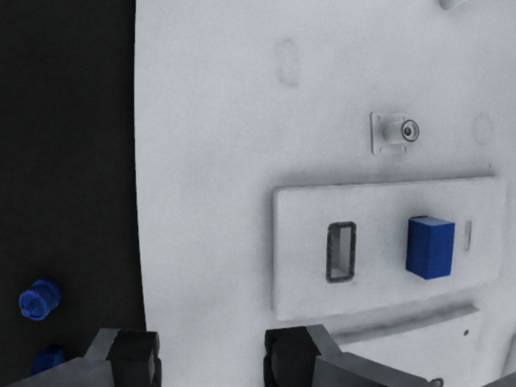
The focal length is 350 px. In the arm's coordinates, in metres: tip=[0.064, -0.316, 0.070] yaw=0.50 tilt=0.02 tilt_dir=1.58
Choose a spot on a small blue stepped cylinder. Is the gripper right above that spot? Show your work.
Small blue stepped cylinder: at (42, 301)
Where the gripper would land: (208, 288)
Offset right in the image ≈ -0.066 m
Offset up in the image ≈ -0.005 m
Image right, in the arm's axes = (cos(yaw), sin(yaw)) = (cos(0.50), sin(0.50)) = (0.878, 0.479)
Image up, in the arm's axes = (-sin(yaw), cos(yaw)) = (-0.479, 0.878)
Move = offset right × image right + offset up × image up = -0.066 × (0.878, 0.479) + (-0.005) × (-0.479, 0.878) = (-0.056, -0.036) m
Target = tip + move = (0.064, -0.316) + (-0.056, -0.036) = (0.008, -0.352) m
Length of the move = √((-0.056)² + (-0.036)²) = 0.067 m
Lined up (within 0.02 m)? 0.067 ≥ 0.02, so no
